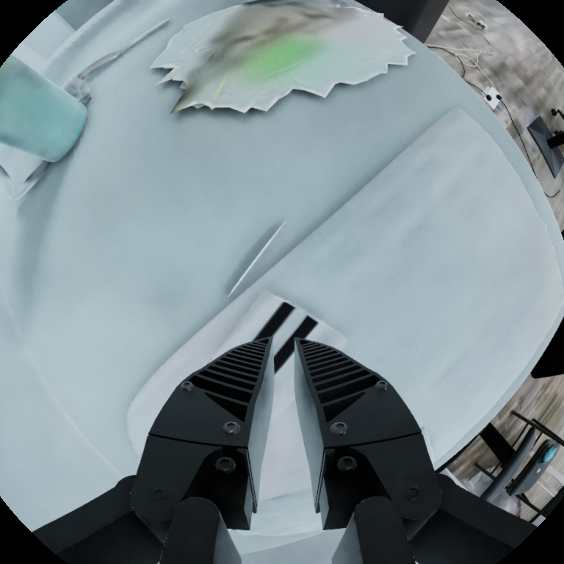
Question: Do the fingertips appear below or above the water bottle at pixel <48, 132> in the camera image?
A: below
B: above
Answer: A

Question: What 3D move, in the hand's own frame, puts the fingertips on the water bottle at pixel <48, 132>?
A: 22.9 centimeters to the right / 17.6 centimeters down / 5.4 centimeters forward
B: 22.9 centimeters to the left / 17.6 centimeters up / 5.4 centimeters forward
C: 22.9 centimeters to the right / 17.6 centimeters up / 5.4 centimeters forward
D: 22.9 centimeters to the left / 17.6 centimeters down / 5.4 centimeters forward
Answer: B

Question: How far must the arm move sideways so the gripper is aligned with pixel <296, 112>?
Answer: 1.0 centimeters to the right.

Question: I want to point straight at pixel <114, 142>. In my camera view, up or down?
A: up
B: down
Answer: A

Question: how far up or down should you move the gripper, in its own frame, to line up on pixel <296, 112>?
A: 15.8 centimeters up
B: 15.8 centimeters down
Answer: A

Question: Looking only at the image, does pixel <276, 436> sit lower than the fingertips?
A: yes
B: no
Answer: A

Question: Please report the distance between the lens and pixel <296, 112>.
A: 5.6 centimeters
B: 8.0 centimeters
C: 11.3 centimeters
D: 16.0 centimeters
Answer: D

